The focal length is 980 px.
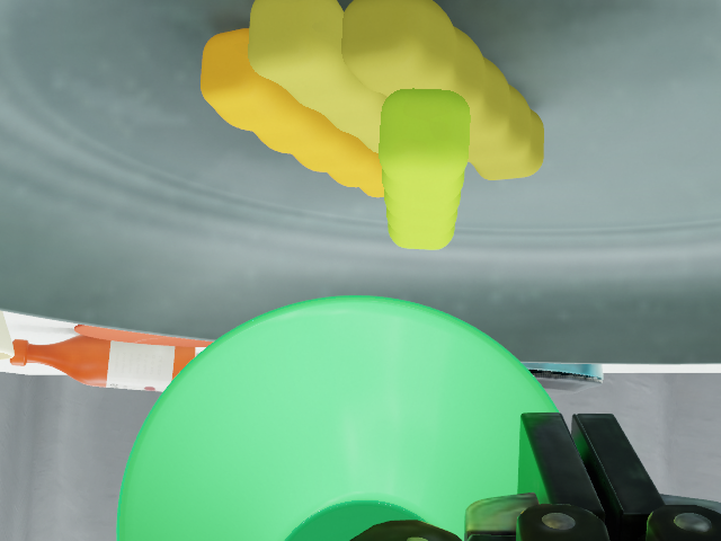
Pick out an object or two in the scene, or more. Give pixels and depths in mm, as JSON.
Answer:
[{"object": "lime green stick", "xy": [432, 121], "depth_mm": 121}]

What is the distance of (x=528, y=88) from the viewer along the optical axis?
0.505ft

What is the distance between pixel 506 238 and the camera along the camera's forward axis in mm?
255

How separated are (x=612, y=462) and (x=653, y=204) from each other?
0.288 ft

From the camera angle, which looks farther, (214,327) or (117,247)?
(214,327)

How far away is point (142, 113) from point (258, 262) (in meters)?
0.088

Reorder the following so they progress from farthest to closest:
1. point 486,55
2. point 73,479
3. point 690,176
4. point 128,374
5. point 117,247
point 73,479
point 128,374
point 117,247
point 690,176
point 486,55

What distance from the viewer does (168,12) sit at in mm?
132

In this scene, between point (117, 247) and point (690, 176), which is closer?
point (690, 176)

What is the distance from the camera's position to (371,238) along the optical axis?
0.840 ft

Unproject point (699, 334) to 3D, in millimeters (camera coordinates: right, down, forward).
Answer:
(90, 17, 263)

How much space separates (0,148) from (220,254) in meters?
0.074

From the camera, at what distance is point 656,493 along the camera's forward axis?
13.9 cm

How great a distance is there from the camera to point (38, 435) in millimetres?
1649

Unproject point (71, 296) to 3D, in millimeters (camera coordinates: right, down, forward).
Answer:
(-68, 6, 230)

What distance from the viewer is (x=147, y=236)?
0.234m

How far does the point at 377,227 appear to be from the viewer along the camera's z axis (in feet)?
0.821

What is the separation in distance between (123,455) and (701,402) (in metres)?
0.904
